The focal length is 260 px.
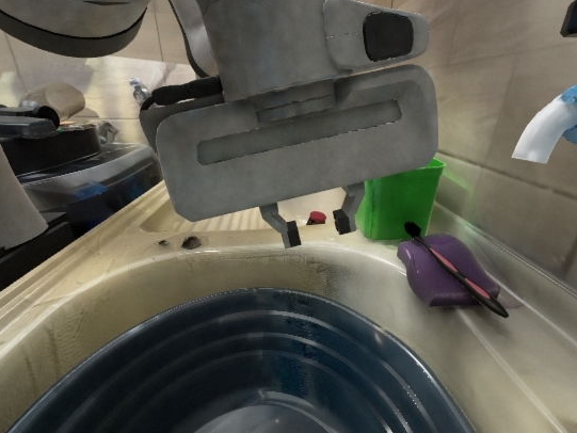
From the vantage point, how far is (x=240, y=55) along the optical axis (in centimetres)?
14.2

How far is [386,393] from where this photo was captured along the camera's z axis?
1.020ft

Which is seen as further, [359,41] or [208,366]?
[208,366]

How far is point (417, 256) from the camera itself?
331 millimetres

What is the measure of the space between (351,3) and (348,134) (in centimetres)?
7.2

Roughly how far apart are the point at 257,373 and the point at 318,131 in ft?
1.18

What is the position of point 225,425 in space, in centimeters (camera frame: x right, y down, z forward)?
(-8.0, 27.1, 35.5)

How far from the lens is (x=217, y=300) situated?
0.36 meters

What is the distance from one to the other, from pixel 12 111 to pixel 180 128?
844 mm

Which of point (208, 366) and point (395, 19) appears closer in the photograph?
point (395, 19)

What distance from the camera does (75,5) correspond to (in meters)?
0.13

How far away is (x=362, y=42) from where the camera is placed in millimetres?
145

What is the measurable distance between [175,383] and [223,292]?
117mm

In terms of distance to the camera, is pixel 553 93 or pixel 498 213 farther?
pixel 498 213

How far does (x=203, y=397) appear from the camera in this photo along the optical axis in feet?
1.20

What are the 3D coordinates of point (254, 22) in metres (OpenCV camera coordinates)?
(-0.017, -0.098, 0.132)

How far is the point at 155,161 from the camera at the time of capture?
3.345 feet
